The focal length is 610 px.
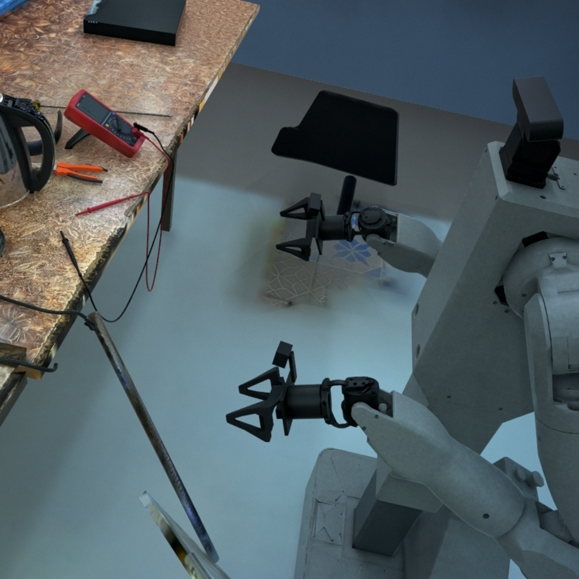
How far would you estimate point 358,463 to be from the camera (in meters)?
1.91

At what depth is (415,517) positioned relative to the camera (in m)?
1.56

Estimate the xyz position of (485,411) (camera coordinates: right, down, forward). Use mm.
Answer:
(389, 243, 1220)

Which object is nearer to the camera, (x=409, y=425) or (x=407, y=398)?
(x=409, y=425)

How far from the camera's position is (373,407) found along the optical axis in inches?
39.02

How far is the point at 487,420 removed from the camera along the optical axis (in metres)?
1.24

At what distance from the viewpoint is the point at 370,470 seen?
1902 mm

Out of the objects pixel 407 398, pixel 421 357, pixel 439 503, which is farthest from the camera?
pixel 439 503

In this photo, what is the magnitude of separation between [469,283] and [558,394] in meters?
0.22

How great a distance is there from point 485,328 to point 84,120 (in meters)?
0.91

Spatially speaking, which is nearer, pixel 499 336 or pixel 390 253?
pixel 499 336

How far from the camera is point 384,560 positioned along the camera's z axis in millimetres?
1699

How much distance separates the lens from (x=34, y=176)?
1191mm

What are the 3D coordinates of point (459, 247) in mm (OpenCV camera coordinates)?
(295, -73, 1067)

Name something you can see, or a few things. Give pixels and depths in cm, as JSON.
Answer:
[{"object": "orange handled pliers", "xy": [64, 169], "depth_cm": 127.6}, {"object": "black cord", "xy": [89, 324], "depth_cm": 105.7}, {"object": "red multimeter", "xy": [113, 131], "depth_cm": 132.9}]

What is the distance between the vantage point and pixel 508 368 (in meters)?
1.14

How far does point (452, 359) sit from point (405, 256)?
0.32 m

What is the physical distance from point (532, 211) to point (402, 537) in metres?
1.06
